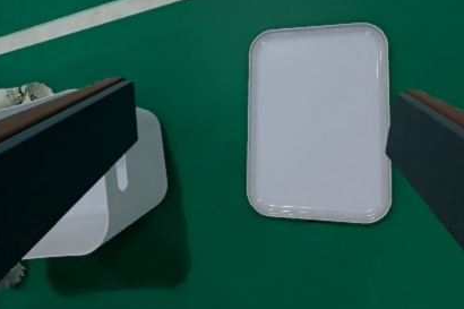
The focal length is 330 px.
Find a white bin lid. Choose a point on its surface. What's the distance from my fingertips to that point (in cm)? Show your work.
Where the fingertips would meet: pixel (261, 105), depth: about 11.4 cm
White bin lid: pixel (321, 152), depth: about 57.7 cm
Forward = object depth - fingertip depth = 57.7 - 11.4 = 46.3 cm
Right of the fingertips: about 12.4 cm
Down from the fingertips: about 6.9 cm
Distance = sqrt(forward^2 + right^2 + down^2) = sqrt(46.3^2 + 12.4^2 + 6.9^2) = 48.4 cm
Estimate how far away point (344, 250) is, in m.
0.554
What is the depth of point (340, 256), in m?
0.554
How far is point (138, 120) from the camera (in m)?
0.579
